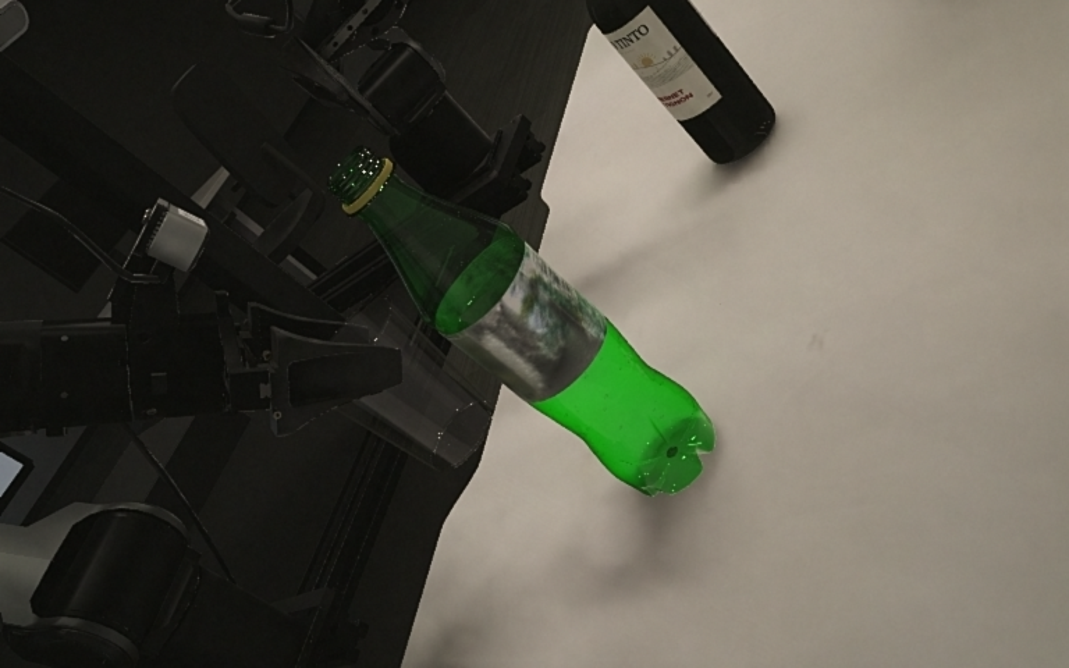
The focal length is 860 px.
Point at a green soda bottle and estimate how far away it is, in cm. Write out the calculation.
Location: (653, 430)
Opposite edges: (478, 363), (560, 275)
Span in the image = √((560 - 478)² + (363 - 275)²) = 120 px
Physical span ≈ 5.9 cm
Depth = focal length × physical span / span in the image = 860 × 5.9 / 120 = 42.3 cm
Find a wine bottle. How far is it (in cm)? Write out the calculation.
Location: (699, 99)
Opposite edges: (651, 91), (717, 36)
Span in the image = √((717 - 651)² + (91 - 36)²) = 86 px
Physical span ≈ 5.9 cm
Depth = focal length × physical span / span in the image = 860 × 5.9 / 86 = 59.0 cm
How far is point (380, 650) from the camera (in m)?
0.953
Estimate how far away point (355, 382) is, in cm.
47.3
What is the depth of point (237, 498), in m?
1.030
